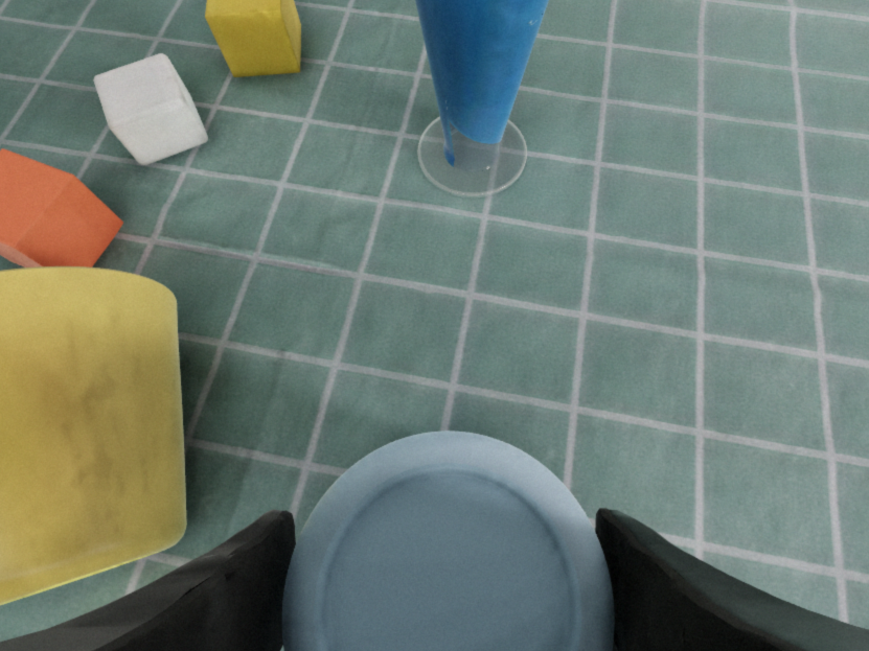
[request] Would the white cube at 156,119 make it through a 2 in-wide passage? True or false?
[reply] True.
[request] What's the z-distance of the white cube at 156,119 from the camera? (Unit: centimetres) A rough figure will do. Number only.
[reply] 23
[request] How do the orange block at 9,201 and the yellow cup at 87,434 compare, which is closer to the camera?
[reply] yellow cup
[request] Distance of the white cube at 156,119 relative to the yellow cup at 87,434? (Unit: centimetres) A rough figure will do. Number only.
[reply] 15
